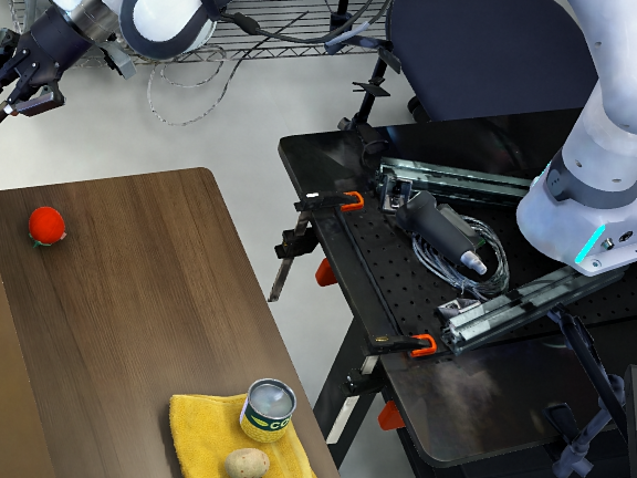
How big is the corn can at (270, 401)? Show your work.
Real size ~ 8.4 cm
Endpoints: (253, 439), (280, 380)
Size in the image = sqrt((280 - 253)**2 + (439 - 380)**2) = 65 px
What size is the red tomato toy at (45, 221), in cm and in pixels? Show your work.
Real size ~ 5.6 cm
Endpoints: (43, 207), (49, 245)
Size in the image = sqrt((49 - 43)**2 + (245 - 207)**2) = 38 px
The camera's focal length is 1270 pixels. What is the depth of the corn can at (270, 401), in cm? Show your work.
Distance = focal length * real size / size in the image = 1270 * 8.4 / 65 = 164.1 cm
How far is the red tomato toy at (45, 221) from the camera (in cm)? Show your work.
Distance = focal length * real size / size in the image = 1270 * 5.6 / 38 = 187.2 cm
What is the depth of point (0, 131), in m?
2.96
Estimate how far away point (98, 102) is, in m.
3.08
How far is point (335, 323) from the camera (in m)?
2.77
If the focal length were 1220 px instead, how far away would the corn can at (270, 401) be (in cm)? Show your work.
Distance = focal length * real size / size in the image = 1220 * 8.4 / 65 = 157.7 cm
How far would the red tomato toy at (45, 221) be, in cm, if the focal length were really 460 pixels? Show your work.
Distance = focal length * real size / size in the image = 460 * 5.6 / 38 = 67.8 cm
